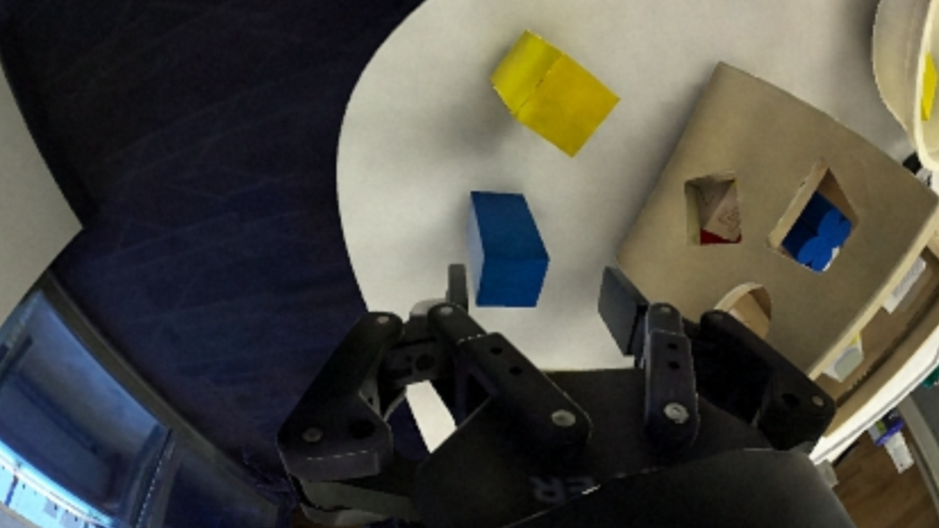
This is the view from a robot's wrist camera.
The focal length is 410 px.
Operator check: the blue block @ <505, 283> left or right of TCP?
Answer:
Left, judging by the image.
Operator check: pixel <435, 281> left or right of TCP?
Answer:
Left, judging by the image.
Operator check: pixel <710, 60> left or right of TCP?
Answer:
Right, judging by the image.
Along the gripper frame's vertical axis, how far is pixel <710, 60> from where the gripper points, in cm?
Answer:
In the gripper's frame, the vertical correction needed to align with pixel <710, 60> is 10.9 centimeters up.
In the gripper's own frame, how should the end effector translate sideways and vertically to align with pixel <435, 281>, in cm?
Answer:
The in-plane displacement from the gripper axis to pixel <435, 281> amounts to 4.5 centimeters left and 3.5 centimeters down.
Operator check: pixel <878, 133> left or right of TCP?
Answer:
Right, judging by the image.
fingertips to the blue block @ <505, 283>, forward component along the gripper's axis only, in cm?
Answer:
0.8 centimeters in the pointing direction.
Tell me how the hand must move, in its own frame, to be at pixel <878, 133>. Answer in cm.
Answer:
It's 29.9 centimeters right, 10.2 centimeters up and 5.8 centimeters forward.
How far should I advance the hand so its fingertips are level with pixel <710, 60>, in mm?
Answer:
Roughly 44 millimeters.
